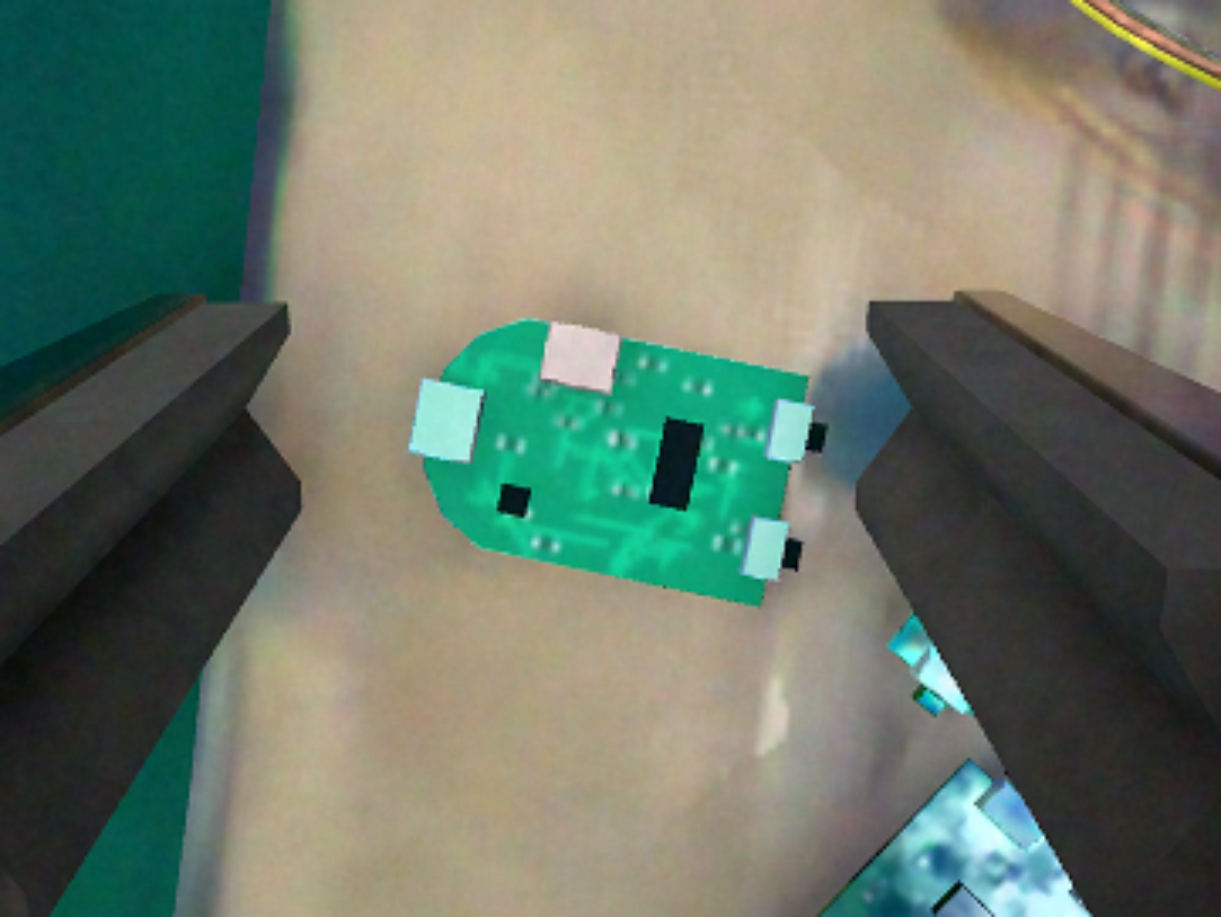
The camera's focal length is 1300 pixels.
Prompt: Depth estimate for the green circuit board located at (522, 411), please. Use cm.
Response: Approximately 13.3 centimetres.

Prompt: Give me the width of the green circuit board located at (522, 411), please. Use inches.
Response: Roughly 0.9 inches.

